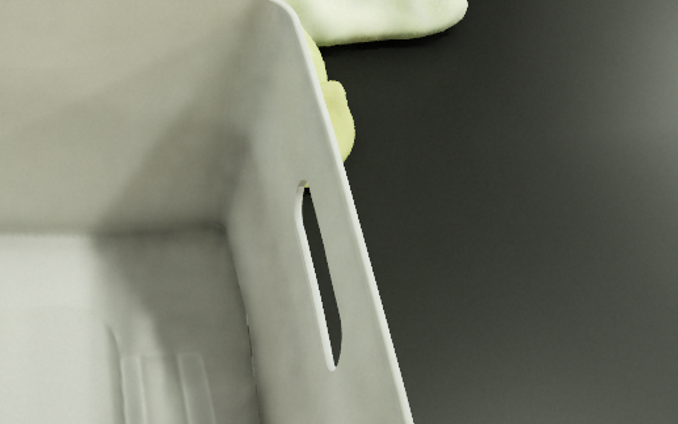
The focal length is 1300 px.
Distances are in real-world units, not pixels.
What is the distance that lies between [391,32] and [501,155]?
4.69 inches

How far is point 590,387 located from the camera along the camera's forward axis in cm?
74.1

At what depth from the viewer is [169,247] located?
2.439 feet

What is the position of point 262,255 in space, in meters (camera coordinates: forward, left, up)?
(0.692, 0.041, -0.023)

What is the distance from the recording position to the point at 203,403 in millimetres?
679

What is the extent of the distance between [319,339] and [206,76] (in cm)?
16.8

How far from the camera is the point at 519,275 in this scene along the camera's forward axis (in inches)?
31.03

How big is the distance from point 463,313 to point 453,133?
150 millimetres

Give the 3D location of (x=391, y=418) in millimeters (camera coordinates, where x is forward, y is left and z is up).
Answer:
(504, -20, -79)

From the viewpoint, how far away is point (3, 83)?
25.90 inches

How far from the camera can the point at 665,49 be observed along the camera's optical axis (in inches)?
38.00

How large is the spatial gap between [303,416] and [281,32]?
192 millimetres

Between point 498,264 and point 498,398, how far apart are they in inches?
3.83

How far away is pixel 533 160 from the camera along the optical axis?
0.858m

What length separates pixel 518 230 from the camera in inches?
32.01

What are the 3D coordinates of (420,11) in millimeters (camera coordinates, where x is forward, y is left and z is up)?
(910, -57, 140)

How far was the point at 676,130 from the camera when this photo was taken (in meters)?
0.905
